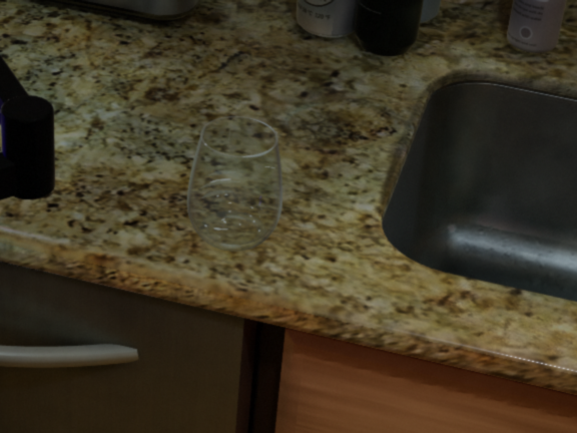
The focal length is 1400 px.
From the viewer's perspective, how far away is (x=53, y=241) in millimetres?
1232

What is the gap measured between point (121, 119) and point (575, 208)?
553mm

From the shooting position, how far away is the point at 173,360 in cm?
126.6

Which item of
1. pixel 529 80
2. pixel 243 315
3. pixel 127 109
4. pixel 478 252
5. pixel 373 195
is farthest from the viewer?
pixel 478 252

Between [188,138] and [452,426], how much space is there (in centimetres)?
38.8

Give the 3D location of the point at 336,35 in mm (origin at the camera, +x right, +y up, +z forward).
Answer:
(54, 204, 1580)

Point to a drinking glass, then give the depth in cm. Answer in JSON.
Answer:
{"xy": [240, 208], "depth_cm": 119.1}

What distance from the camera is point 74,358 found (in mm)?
1267

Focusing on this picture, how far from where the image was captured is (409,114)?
4.795ft

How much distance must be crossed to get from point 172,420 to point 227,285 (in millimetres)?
179

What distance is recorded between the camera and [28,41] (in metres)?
1.524

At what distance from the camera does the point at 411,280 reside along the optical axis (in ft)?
4.023

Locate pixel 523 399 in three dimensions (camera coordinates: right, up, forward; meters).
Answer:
(0.203, -0.158, 1.204)

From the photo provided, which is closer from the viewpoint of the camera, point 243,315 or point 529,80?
point 243,315

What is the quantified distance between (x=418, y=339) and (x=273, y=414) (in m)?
0.210

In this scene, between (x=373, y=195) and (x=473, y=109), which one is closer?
(x=373, y=195)

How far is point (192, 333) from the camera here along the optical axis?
1.243 m

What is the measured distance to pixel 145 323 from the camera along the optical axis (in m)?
1.250
